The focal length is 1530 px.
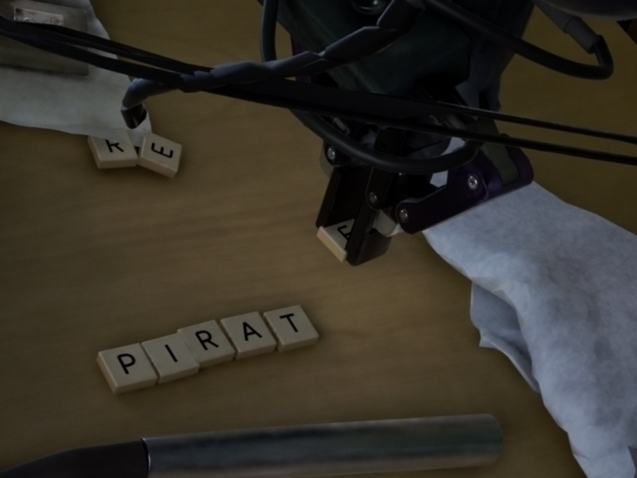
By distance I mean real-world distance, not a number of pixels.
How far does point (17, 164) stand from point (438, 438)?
0.231 metres

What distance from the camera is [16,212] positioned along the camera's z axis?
676 mm

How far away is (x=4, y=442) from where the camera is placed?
0.590 meters

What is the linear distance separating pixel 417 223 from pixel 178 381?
12.0cm

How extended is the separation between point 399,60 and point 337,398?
0.724ft

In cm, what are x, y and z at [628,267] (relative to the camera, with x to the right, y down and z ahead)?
(14.5, 1.3, 71.6)

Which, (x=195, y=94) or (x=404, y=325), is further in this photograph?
(x=195, y=94)

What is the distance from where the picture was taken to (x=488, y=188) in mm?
579

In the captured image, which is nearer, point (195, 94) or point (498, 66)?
point (498, 66)

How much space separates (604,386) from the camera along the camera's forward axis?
2.177 ft

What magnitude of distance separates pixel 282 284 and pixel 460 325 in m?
0.086

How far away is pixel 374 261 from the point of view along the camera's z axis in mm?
723

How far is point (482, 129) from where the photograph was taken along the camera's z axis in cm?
58.6

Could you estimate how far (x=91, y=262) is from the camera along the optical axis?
66.8 cm

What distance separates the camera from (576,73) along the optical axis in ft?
1.614

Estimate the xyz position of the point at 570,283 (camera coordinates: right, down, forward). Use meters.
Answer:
(0.115, 0.020, 0.696)

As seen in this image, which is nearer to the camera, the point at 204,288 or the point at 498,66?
the point at 498,66

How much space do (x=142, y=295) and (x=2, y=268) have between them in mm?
61

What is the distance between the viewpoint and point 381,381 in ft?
2.199

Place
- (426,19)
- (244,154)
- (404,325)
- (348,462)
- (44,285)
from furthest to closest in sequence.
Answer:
(244,154) > (404,325) > (44,285) > (348,462) > (426,19)

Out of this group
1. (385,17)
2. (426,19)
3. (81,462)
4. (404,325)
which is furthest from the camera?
(404,325)

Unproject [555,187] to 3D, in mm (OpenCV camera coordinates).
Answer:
(125, -27, 803)

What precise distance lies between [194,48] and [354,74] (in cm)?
32.9
